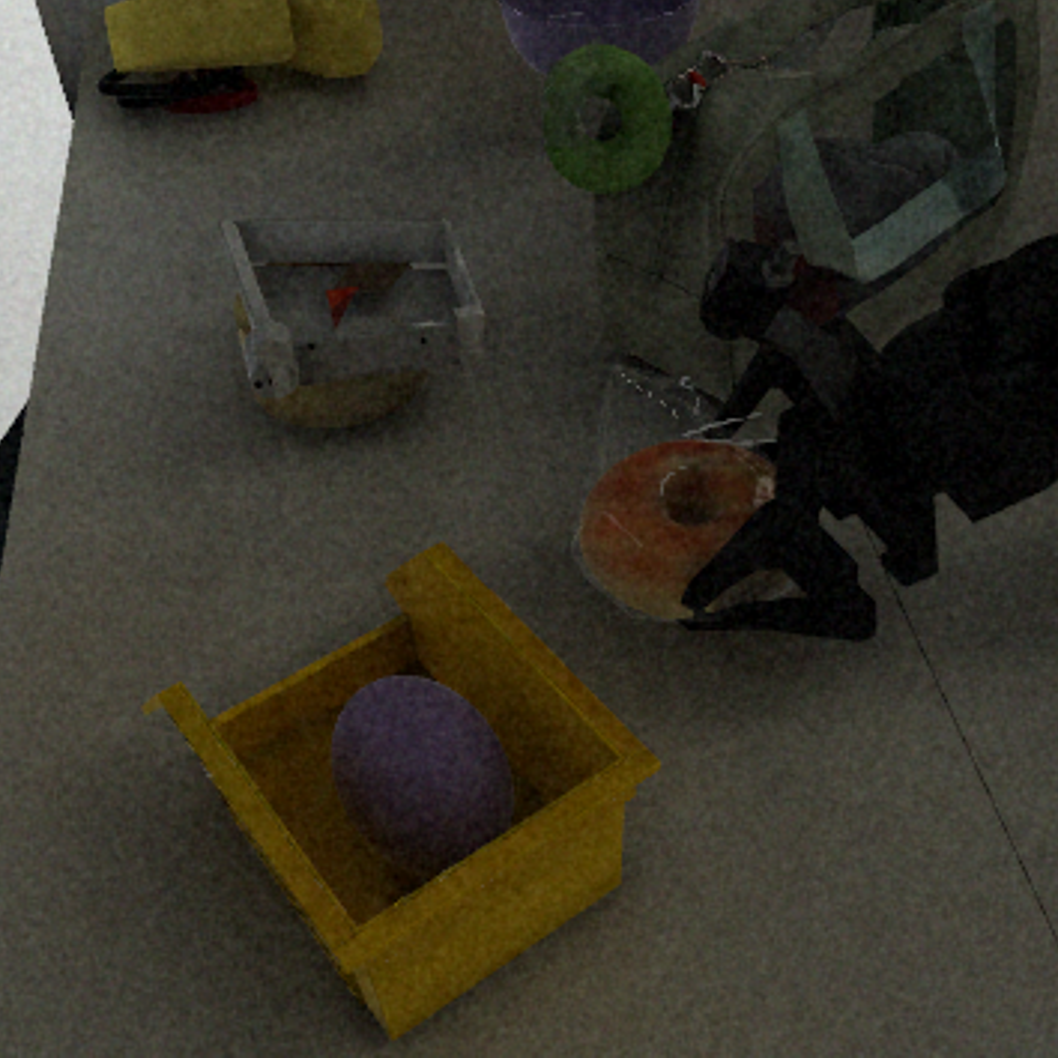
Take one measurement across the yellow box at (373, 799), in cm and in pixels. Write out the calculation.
Actual size: about 12.5 cm
Endpoints: (272, 875), (561, 661)
Size in pixels = sqrt((561 - 272)^2 + (875 - 661)^2) = 360 px
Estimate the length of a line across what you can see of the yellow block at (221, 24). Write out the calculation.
Actual size: about 12.3 cm
Endpoints: (108, 31), (289, 20)
Size in pixels = sqrt((289 - 108)^2 + (31 - 20)^2) = 181 px
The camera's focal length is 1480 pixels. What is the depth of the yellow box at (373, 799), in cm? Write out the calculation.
Distance = focal length * actual size / size in pixels = 1480 * 12.5 / 360 = 51.4 cm
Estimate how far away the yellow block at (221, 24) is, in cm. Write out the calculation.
Distance = focal length * actual size / size in pixels = 1480 * 12.3 / 181 = 100.6 cm
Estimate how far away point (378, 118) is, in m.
1.003
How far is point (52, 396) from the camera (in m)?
0.794
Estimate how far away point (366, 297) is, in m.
0.752
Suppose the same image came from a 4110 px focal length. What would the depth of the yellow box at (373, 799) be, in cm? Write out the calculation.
Distance = focal length * actual size / size in pixels = 4110 * 12.5 / 360 = 142.7 cm
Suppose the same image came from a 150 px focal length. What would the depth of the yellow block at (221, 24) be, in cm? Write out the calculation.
Distance = focal length * actual size / size in pixels = 150 * 12.3 / 181 = 10.2 cm
